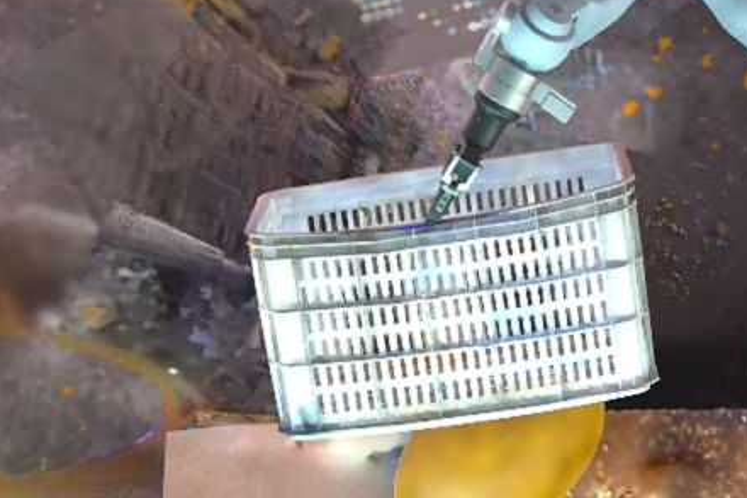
the plastic basket located at (617, 335) width: 0.52 m.
the plastic basket located at (617, 335) z distance from camera: 4.00 m.
